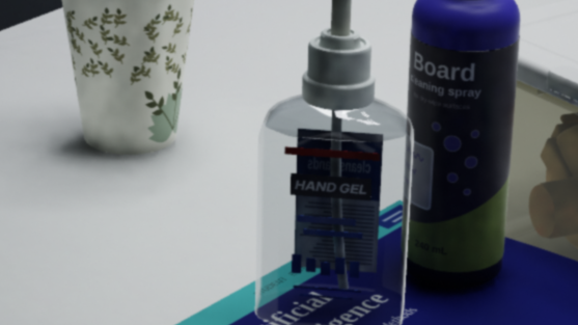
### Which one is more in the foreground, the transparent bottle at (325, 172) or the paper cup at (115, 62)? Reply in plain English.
The transparent bottle is closest.

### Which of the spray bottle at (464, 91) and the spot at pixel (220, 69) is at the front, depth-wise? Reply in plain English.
The spray bottle at (464, 91) is nearer.

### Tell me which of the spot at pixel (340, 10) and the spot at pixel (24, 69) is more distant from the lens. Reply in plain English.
The spot at pixel (24, 69) is further away.

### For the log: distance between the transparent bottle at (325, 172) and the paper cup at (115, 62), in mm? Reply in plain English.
Roughly 308 millimetres.

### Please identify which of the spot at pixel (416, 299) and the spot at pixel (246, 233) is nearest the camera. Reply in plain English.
The spot at pixel (416, 299) is closest.

